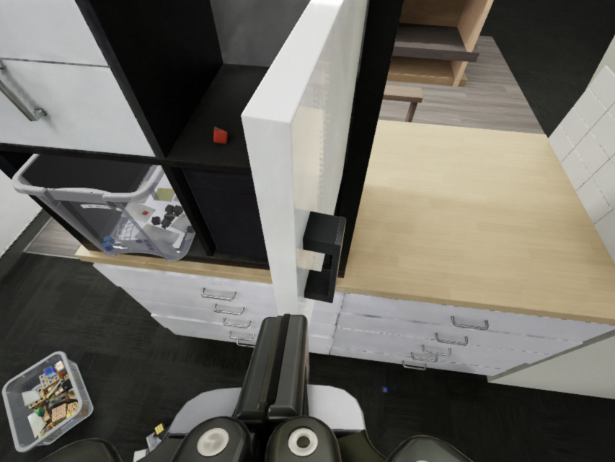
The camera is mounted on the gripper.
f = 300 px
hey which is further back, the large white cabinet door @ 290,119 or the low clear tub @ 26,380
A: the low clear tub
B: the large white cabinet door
A

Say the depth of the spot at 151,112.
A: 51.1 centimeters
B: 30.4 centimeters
A

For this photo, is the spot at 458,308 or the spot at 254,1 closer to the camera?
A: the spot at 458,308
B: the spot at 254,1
B

